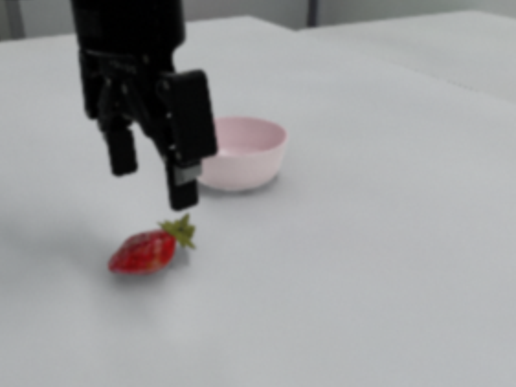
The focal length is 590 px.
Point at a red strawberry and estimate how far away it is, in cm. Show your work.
Position in the image: (153, 252)
Edges: (111, 271), (194, 227)
Span in pixels = √((194 - 111)² + (271 - 227)²) = 94 px
Physical span ≈ 7.8 cm
Depth = focal length · physical span / span in pixels = 590 · 7.8 / 94 = 49.0 cm
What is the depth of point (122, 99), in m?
0.44
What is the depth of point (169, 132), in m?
0.43
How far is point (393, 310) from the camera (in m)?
0.46
